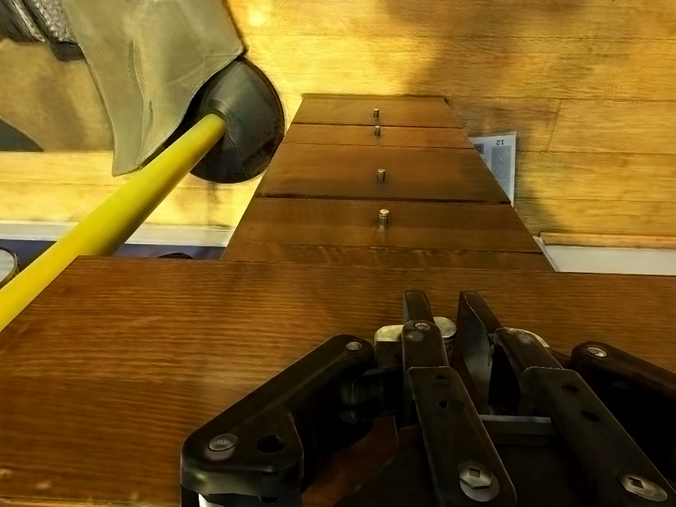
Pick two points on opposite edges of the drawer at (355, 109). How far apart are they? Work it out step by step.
Physical size ≈ 35.0 cm
Edge pixels: (298, 108), (452, 113)
Apparent size = √((452 - 298)² + (113 - 108)²) = 154 px
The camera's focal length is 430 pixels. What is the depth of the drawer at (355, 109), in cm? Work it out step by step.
Distance = focal length · physical size / apparent size = 430 · 35.0 / 154 = 97.7 cm
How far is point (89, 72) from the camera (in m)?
1.100
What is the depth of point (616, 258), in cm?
123.9
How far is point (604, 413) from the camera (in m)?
0.084
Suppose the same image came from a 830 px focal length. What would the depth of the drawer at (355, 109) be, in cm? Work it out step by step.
Distance = focal length · physical size / apparent size = 830 · 35.0 / 154 = 188.6 cm
